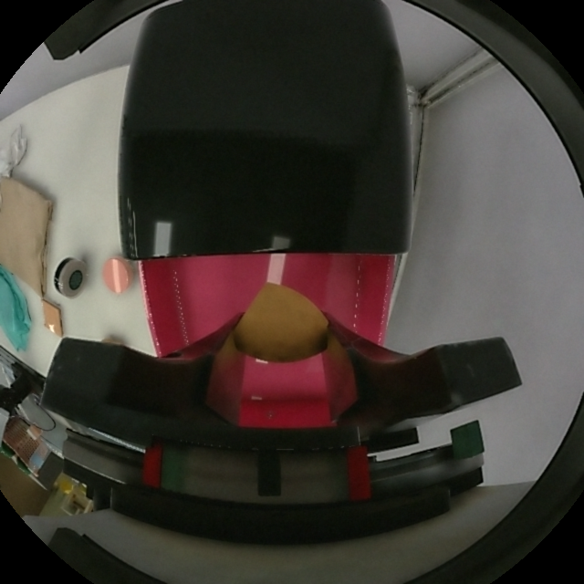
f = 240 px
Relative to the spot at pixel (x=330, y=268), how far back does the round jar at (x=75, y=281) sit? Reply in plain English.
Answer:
The range offset of the round jar at (x=75, y=281) beyond the spot at pixel (x=330, y=268) is 100 millimeters.
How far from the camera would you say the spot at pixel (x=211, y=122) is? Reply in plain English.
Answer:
The camera's distance to the spot at pixel (x=211, y=122) comes out to 100 millimeters.
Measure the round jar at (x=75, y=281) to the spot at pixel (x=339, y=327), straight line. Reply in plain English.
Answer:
The round jar at (x=75, y=281) and the spot at pixel (x=339, y=327) are 407 millimeters apart.
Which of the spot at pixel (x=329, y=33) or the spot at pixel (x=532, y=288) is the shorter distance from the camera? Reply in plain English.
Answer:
Of the spot at pixel (x=329, y=33) and the spot at pixel (x=532, y=288), the shallower in depth is the spot at pixel (x=329, y=33).
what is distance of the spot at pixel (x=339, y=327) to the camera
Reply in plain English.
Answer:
The spot at pixel (x=339, y=327) lies at roughly 115 millimeters from the camera.
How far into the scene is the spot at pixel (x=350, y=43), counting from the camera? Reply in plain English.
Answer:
The spot at pixel (x=350, y=43) has a depth from the camera of 83 millimeters.
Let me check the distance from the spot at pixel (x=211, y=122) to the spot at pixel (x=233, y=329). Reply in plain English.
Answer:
The direct distance between the spot at pixel (x=211, y=122) and the spot at pixel (x=233, y=329) works out to 107 millimeters.
